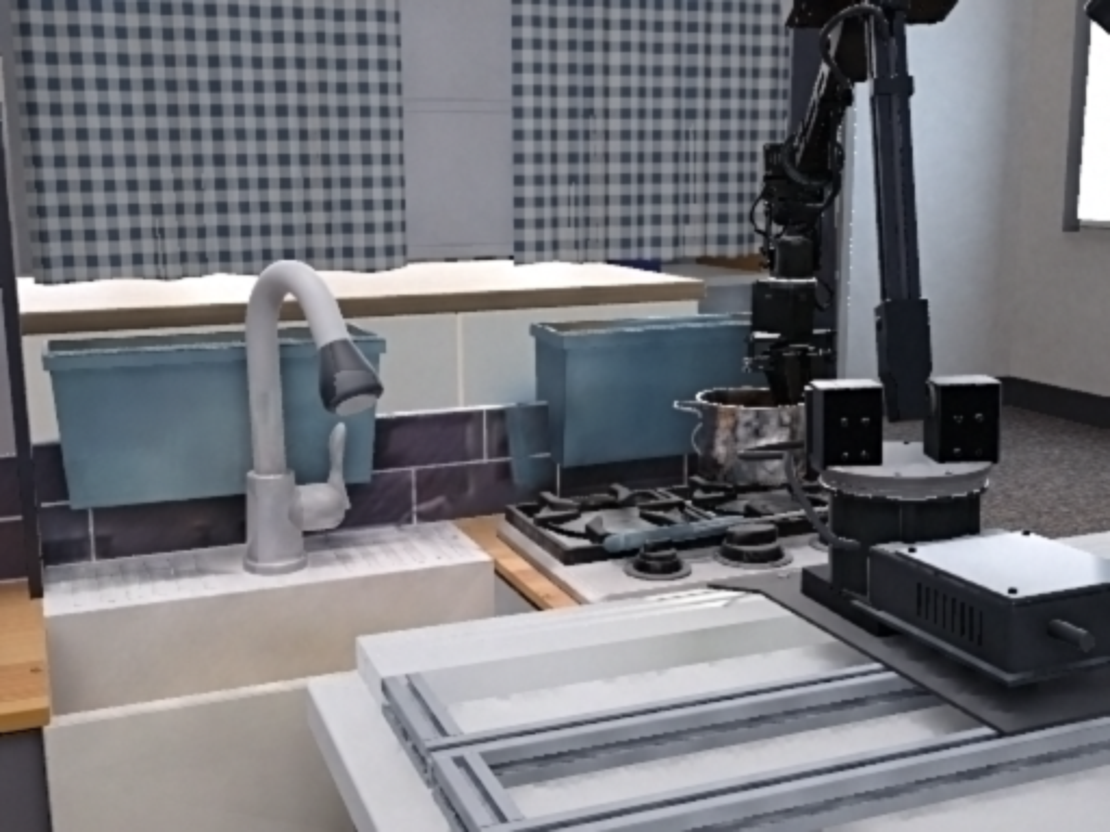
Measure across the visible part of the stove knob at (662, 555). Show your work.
Actual span ~ 2.9 cm
Edge pixels: (637, 555), (678, 555)
Apparent span = 678 - 637 = 41 px
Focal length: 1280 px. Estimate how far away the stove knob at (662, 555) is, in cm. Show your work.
Distance = focal length * actual span / apparent span = 1280 * 2.9 / 41 = 90.5 cm
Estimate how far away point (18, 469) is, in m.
0.89
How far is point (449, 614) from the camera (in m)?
0.98
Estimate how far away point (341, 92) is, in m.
0.99
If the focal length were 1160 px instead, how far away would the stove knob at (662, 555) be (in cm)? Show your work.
Distance = focal length * actual span / apparent span = 1160 * 2.9 / 41 = 82.0 cm
